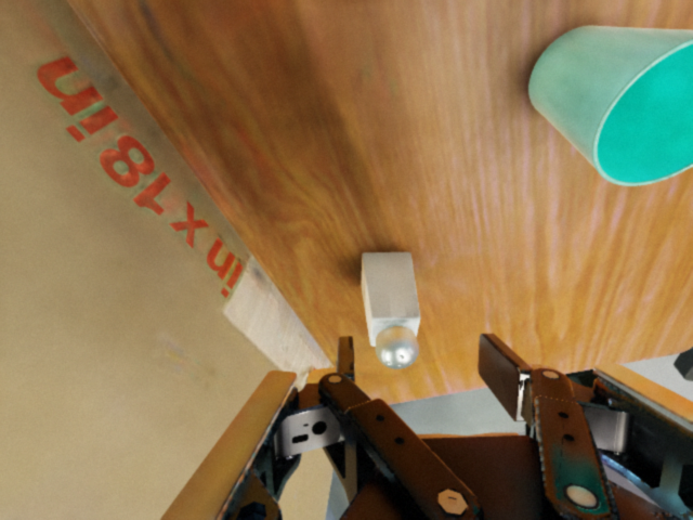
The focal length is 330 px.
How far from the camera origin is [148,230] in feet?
0.63

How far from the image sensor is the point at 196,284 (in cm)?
21.7

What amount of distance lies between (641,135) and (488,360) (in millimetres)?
115

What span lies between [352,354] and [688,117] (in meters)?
0.16

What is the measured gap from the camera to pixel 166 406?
7.36 inches

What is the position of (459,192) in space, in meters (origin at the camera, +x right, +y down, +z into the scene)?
(0.070, -0.042, 0.202)

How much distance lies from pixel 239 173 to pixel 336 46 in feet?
0.28

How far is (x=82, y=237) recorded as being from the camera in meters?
0.16

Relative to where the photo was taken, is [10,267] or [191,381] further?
[191,381]

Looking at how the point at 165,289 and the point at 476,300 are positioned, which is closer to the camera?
the point at 165,289

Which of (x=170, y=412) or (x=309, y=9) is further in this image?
(x=170, y=412)

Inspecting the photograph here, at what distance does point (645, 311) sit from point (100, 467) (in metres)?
0.40

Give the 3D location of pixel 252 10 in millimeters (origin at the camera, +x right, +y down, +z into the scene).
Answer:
(-41, -108, 141)

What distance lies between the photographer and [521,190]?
202mm

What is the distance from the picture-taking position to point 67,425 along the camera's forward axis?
143mm

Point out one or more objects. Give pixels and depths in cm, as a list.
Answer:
- green cup (644,106): 14.0 cm
- block (378,283): 21.1 cm

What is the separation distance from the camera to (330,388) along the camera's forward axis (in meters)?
0.11

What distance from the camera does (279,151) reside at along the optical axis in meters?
0.18
